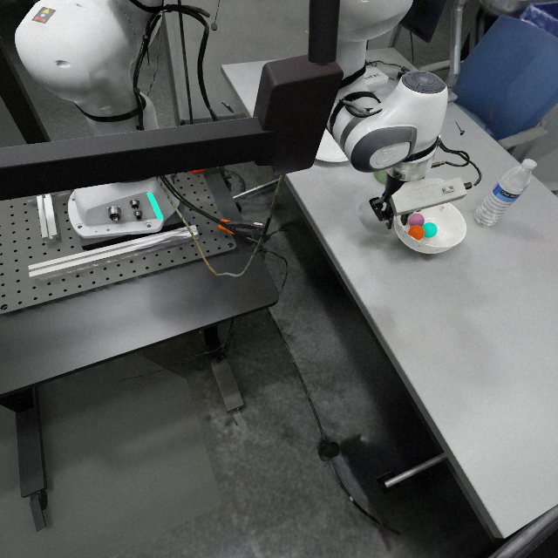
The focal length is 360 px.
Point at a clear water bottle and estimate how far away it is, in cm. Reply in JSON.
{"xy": [520, 179], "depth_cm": 85.6}
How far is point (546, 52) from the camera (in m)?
1.429
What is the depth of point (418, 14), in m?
1.214
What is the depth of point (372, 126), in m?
0.577
